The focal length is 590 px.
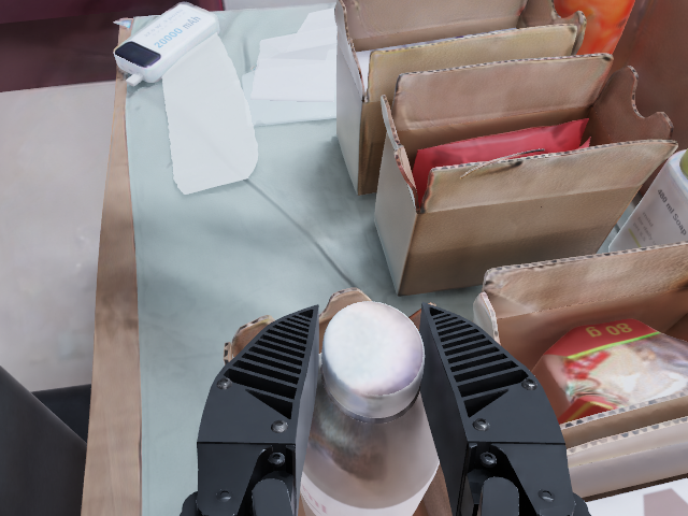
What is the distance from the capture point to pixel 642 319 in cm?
51.4

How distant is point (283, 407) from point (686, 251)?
39.0 cm

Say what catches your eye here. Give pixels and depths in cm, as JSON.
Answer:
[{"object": "white power bank", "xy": [156, 44], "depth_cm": 80.1}, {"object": "white sheet", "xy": [202, 160], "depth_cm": 71.5}]

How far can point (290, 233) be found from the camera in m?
0.66

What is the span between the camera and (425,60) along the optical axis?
0.56m

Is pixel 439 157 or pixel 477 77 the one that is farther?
pixel 439 157

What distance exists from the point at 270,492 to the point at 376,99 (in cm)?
50.4

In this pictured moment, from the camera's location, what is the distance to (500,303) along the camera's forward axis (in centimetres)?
43.0

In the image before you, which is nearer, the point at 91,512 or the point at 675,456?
the point at 675,456

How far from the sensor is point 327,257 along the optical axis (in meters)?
0.65

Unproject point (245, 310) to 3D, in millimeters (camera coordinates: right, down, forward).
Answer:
(-101, 53, 608)

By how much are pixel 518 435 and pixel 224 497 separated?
0.07 metres

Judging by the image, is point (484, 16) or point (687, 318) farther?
point (484, 16)

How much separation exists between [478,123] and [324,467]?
44.2cm

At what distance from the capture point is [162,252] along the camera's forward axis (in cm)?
64.5

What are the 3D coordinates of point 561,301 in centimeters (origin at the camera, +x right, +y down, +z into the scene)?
(16.5, 3.3, 45.0)

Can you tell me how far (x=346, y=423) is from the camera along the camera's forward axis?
192 millimetres

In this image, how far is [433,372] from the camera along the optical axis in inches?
6.65
